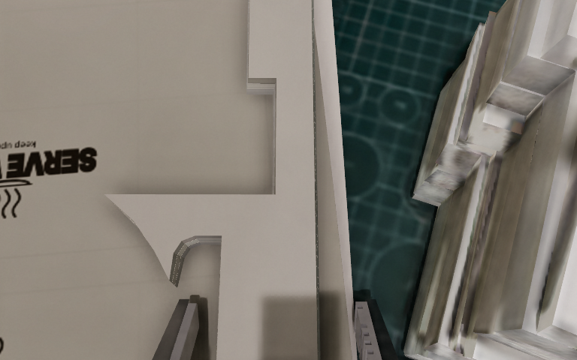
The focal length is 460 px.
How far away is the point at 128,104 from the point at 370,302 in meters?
0.13

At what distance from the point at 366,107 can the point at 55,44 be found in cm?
14.5

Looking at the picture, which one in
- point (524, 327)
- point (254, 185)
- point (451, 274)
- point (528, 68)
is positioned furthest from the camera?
point (254, 185)

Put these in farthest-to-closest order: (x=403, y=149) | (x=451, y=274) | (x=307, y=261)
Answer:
(x=403, y=149) → (x=307, y=261) → (x=451, y=274)

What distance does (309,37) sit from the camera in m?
0.20

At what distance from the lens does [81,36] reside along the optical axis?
0.686 ft

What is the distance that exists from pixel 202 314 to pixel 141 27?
13.1 centimetres

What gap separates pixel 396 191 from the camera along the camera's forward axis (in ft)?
0.68

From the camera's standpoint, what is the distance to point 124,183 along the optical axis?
0.623 ft

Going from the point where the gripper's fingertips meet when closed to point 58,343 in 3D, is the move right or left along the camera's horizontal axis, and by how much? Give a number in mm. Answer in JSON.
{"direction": "left", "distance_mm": 82}

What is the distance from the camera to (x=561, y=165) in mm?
104

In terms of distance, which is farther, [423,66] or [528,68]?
[423,66]

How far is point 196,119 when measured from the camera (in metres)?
0.20

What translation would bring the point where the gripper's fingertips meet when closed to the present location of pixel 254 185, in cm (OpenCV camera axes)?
(-1.0, -4.6, 2.5)

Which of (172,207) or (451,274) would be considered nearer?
(451,274)

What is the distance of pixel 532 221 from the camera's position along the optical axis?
0.11 metres

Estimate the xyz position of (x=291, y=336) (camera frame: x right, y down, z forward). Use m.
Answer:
(0.001, 0.055, 0.163)

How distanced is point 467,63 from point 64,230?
0.17 meters

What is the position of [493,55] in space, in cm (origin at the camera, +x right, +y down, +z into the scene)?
(6.6, -4.0, 14.7)

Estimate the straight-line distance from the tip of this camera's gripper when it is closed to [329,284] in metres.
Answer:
0.03

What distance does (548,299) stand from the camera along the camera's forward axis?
0.09 m

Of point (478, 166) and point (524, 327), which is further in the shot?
point (478, 166)

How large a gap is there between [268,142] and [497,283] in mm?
110

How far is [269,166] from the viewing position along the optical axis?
7.57 inches

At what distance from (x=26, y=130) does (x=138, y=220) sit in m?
0.07

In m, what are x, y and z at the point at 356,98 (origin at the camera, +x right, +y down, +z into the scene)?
(0.032, -0.039, 0.219)

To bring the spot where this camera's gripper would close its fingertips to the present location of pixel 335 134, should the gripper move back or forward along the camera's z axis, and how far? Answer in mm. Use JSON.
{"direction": "forward", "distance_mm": 45}
